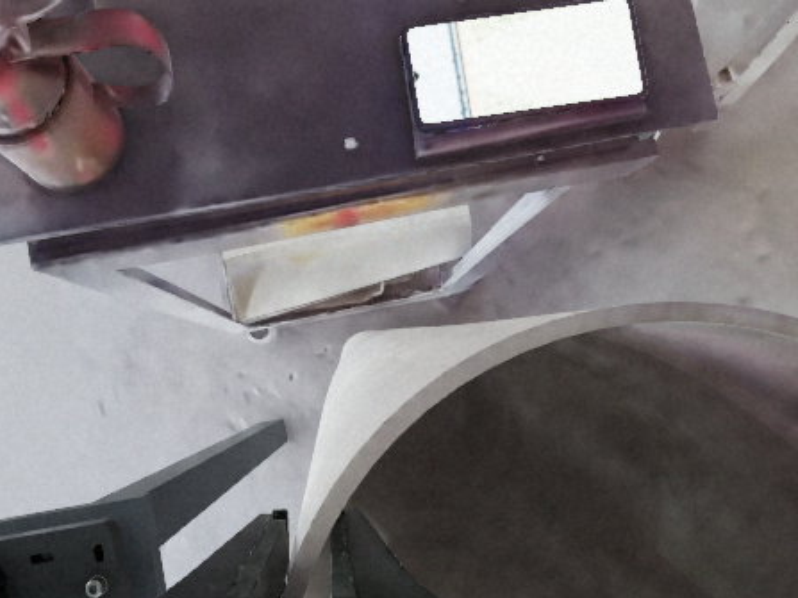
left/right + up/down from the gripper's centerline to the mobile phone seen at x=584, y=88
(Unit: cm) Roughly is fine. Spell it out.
seventeen centimetres right and twelve centimetres up
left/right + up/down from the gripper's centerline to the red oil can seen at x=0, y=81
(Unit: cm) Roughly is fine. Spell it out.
seventeen centimetres left and eleven centimetres up
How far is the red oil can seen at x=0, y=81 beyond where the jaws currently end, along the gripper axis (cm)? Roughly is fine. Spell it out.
twenty-two centimetres
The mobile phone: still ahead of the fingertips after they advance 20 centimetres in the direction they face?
yes
